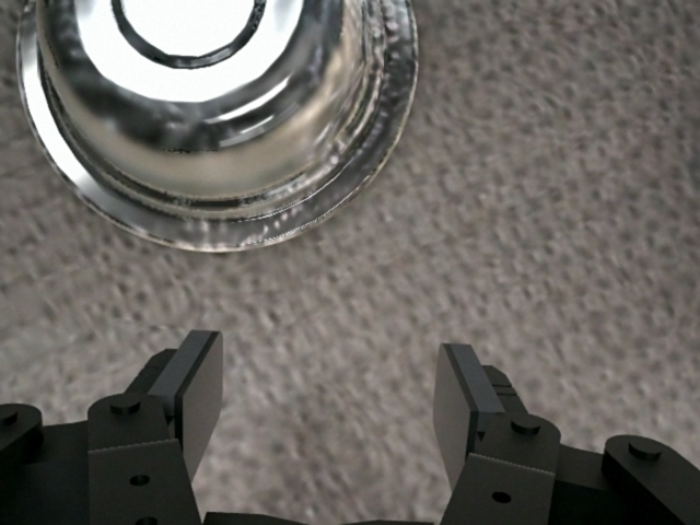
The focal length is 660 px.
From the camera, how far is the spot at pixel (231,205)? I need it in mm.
It's about 206 mm away.
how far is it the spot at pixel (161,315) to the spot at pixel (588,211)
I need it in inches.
~5.8 in
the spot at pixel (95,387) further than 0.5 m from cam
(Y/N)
N
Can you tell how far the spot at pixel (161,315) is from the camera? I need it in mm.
About 216 mm.
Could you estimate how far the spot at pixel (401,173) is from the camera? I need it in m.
Somewhere near 0.219 m.
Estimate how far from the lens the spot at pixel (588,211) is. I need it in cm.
Estimated at 22.0 cm.
